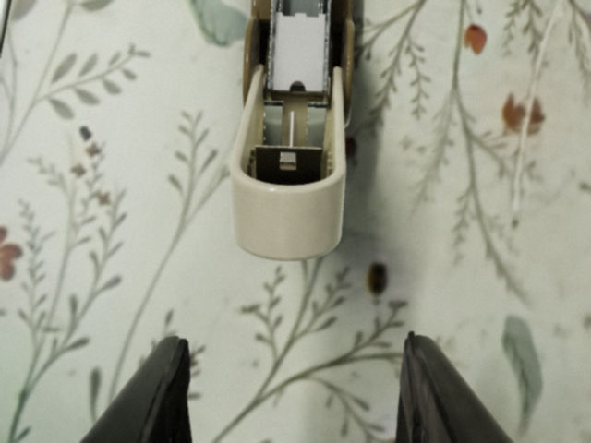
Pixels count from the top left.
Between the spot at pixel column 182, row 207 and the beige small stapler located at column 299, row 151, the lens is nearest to the beige small stapler located at column 299, row 151.
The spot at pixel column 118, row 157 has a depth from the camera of 19.3 centimeters.
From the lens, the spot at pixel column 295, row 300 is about 19.1 centimeters away.
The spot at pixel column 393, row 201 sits 19.2 centimeters from the camera.
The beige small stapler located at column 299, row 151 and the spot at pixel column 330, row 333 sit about 7.6 centimeters from each other.
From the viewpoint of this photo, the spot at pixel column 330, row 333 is 19.0 centimeters away.
